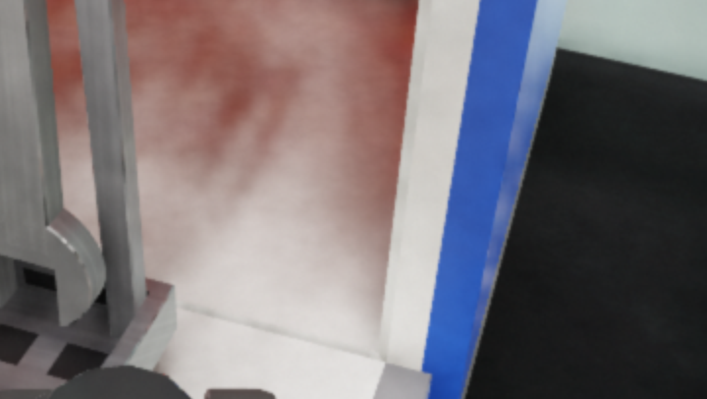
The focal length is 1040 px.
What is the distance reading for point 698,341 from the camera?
230 mm

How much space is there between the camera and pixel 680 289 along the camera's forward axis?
24.3 centimetres

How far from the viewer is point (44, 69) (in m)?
0.13

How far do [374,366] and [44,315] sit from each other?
0.06 metres

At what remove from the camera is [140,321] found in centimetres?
15.1

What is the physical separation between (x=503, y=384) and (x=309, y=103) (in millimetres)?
77

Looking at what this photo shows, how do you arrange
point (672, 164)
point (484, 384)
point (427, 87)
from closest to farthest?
1. point (427, 87)
2. point (484, 384)
3. point (672, 164)

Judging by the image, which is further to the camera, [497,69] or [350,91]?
[350,91]

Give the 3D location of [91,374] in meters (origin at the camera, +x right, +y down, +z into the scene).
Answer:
(-0.027, 0.018, 0.103)

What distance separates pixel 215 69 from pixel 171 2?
0.04m

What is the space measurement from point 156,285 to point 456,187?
48mm

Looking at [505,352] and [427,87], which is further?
[505,352]

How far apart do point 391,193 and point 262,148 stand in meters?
0.03

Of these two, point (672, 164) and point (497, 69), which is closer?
point (497, 69)

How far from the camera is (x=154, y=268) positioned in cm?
19.2

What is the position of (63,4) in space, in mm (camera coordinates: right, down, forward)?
(-77, -52, 271)

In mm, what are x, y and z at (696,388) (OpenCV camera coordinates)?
(70, 39, 219)

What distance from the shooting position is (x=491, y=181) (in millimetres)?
150

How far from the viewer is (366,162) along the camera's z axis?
22.3cm

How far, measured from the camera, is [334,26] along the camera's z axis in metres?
0.27

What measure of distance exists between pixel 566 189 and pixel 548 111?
0.04 metres

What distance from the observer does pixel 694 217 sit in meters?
0.27

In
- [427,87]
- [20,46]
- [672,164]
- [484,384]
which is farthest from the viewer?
[672,164]
